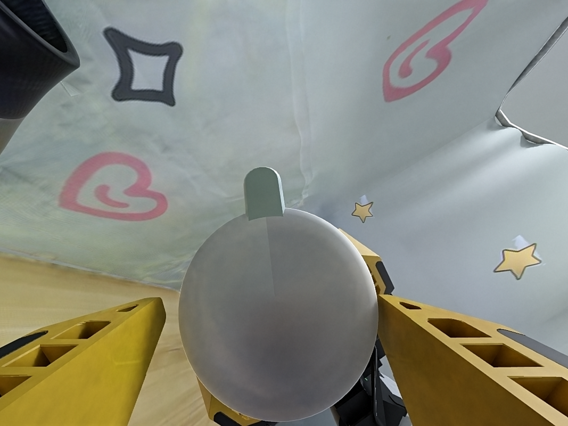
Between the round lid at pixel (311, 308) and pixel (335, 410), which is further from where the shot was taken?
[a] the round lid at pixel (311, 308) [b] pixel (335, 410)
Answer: b
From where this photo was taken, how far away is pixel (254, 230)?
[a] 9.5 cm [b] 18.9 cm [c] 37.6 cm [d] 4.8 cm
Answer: a
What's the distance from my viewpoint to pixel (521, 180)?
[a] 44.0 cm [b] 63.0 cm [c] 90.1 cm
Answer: b
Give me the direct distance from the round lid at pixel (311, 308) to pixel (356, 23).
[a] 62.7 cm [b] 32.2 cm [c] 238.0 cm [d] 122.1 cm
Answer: b
